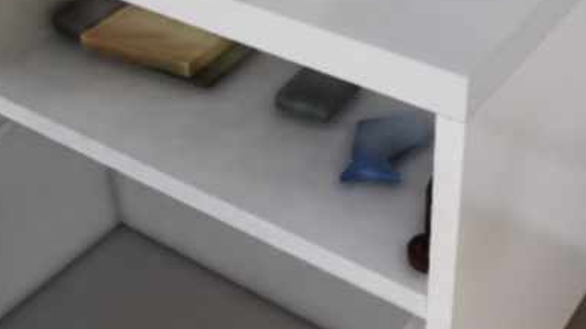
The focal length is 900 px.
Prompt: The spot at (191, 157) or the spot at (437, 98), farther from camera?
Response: The spot at (191, 157)

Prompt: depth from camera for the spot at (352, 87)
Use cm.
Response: Approximately 82.6 cm

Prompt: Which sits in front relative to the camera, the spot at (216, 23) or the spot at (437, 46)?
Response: The spot at (437, 46)

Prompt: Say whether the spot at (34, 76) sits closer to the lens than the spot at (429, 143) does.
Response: No

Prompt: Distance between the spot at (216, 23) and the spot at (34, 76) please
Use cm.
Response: Approximately 34.3 cm

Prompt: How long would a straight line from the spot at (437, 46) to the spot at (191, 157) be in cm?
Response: Approximately 30.9 cm

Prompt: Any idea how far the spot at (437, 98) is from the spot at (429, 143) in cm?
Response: Approximately 24.9 cm

